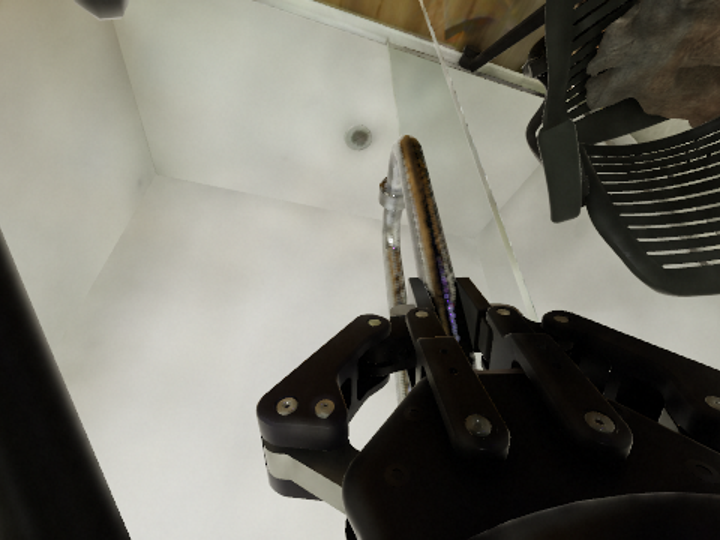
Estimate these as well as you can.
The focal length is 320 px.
Prompt: From where this photo was taken, how far away is the black chair @ (x=557, y=150)?
Response: 0.507 m

Prompt: Point (x=443, y=398): more than 0.2 m from the lens or not?
Response: no

Prompt: camera to point (x=633, y=233) distance pls
Response: 0.560 m

Prompt: How do point (x=668, y=60) and point (x=647, y=401) compare, which is closer to the camera?
Response: point (x=647, y=401)

Prompt: Which is nearer in depth, point (x=414, y=185) or point (x=569, y=468)?
Response: point (x=569, y=468)

